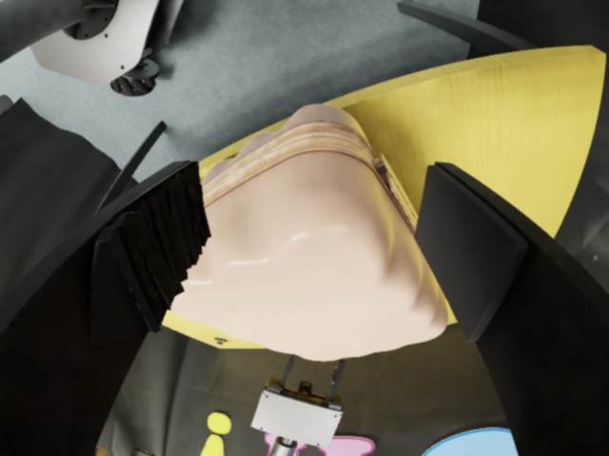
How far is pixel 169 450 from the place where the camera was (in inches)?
30.43

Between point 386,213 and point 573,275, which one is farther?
point 386,213

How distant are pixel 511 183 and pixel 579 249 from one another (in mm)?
554

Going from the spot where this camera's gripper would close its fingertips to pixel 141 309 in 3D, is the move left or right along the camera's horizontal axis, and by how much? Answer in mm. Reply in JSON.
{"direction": "left", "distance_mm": 37}

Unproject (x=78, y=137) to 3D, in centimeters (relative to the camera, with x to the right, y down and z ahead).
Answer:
(-118.7, -47.7, 96.4)

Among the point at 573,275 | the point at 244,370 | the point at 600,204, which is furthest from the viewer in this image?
the point at 244,370

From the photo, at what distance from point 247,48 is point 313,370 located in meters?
1.134

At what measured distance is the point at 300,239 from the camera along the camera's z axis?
0.127 metres

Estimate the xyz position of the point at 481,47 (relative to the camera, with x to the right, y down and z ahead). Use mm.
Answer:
(291, -297, 289)

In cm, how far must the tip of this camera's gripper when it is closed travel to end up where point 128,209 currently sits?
5.3

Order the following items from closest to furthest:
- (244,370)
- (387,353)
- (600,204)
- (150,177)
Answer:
(150,177), (600,204), (387,353), (244,370)

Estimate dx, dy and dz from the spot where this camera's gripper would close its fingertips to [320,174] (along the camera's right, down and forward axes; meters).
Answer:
(0.006, -0.019, 0.053)

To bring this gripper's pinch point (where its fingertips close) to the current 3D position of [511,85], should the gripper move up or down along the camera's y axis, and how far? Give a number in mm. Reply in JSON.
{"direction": "up", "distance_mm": 125}

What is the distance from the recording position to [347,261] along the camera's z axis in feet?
0.459

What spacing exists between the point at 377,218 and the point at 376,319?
0.119 m

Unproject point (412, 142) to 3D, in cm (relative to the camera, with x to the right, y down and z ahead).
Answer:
(10.6, -8.4, 23.3)

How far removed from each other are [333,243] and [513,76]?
0.761 feet

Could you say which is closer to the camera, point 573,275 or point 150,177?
point 573,275

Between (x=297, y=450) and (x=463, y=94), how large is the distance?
0.879 metres

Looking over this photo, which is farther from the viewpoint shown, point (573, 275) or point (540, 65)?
point (540, 65)

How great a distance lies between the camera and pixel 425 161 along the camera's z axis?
25.1 cm

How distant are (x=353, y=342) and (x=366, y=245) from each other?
0.611 feet

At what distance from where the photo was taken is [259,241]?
14.5 cm

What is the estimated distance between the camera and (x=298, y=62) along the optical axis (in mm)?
801

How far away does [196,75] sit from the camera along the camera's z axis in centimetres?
82.8

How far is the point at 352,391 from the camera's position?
672mm

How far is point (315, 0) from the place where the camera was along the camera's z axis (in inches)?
24.33
